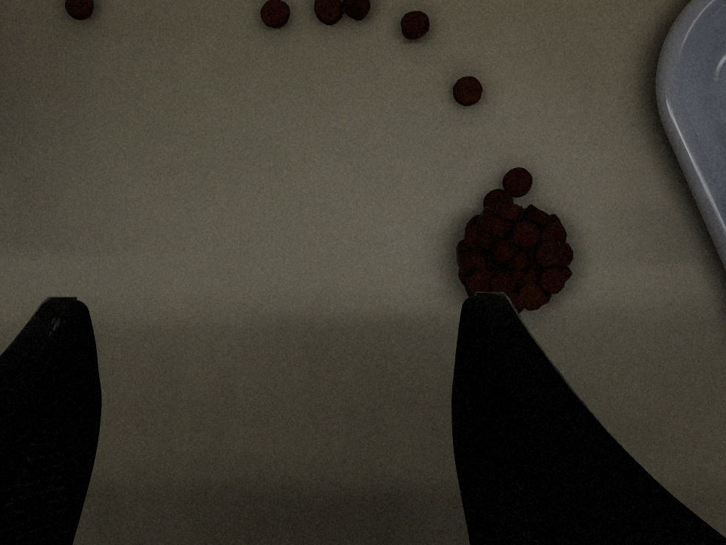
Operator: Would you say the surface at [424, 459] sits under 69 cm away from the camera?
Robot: yep
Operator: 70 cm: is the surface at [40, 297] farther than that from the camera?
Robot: nope
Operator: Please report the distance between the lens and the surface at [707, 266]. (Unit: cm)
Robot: Maybe 27.2 cm.
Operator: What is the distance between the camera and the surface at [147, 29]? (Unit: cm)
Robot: Approximately 27.9 cm.
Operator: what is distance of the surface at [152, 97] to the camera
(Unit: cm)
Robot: Its depth is about 27.9 cm.
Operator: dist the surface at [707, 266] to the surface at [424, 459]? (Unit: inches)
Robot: Roughly 3.6 in.
